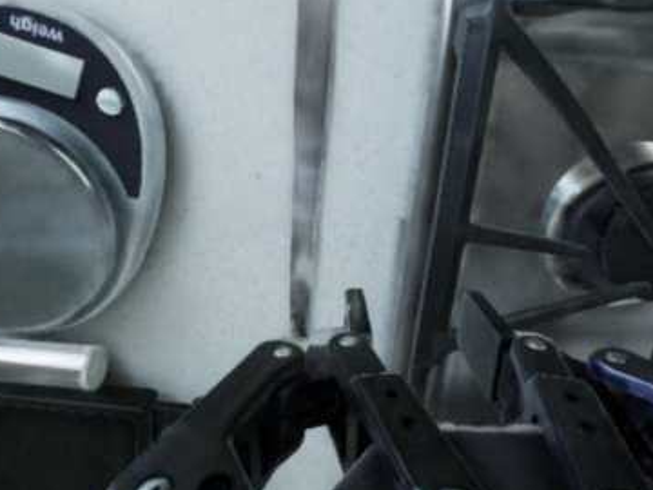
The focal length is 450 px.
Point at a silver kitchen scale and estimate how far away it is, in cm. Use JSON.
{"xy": [42, 167], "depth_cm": 24.5}
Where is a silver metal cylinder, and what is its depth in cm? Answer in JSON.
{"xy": [19, 358], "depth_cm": 29.1}
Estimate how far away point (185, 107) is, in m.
0.271
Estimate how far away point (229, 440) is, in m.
0.086
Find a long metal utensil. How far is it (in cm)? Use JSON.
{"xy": [311, 146], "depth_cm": 27.4}
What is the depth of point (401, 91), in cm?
26.8
